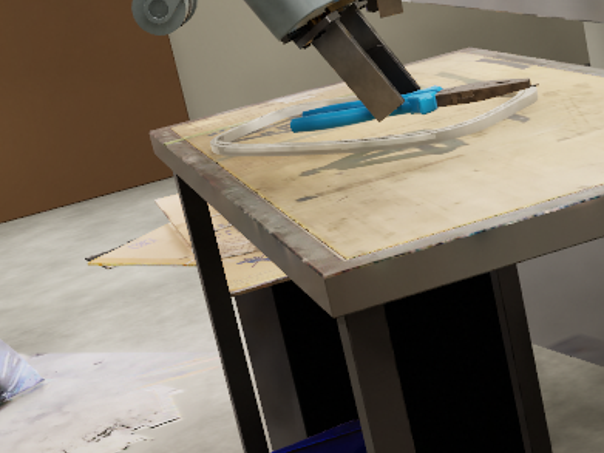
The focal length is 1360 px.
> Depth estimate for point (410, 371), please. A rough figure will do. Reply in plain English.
In camera coordinates, point (410, 371) has a depth of 215cm.
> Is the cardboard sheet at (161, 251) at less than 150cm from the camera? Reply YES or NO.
NO
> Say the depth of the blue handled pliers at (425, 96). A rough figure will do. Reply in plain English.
Measured from the camera, the blue handled pliers at (425, 96) is 114cm away.
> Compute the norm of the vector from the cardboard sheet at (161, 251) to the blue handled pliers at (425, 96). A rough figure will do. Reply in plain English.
As the crow flies, the cardboard sheet at (161, 251) to the blue handled pliers at (425, 96) is 109cm.
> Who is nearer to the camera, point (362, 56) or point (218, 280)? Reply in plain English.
Comparing point (362, 56) with point (218, 280), the nearer to the camera is point (362, 56).
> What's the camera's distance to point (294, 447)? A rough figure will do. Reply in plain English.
Along the camera's viewing axis, point (294, 447) is 180cm out.
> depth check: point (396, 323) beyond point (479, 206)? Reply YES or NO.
YES
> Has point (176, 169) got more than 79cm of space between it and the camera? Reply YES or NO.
YES
